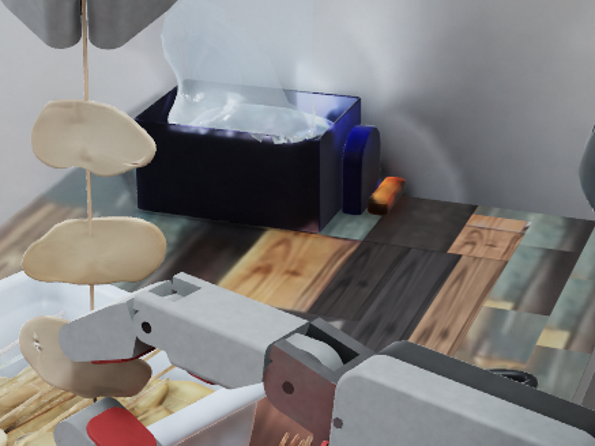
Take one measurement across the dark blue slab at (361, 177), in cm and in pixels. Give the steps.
Actual size ≈ 8.1 cm
Opposite edges: (361, 125), (361, 214)
Size in the image = 214 − 125 = 89 px
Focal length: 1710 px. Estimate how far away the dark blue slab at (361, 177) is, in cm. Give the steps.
Distance = focal length × actual size ÷ size in the image = 1710 × 8.1 ÷ 89 = 155.6 cm
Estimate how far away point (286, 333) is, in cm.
74.7
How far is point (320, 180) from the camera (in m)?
1.484
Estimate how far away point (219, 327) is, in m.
0.750
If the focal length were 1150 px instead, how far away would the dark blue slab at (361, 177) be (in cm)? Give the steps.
Distance = focal length × actual size ÷ size in the image = 1150 × 8.1 ÷ 89 = 104.7 cm
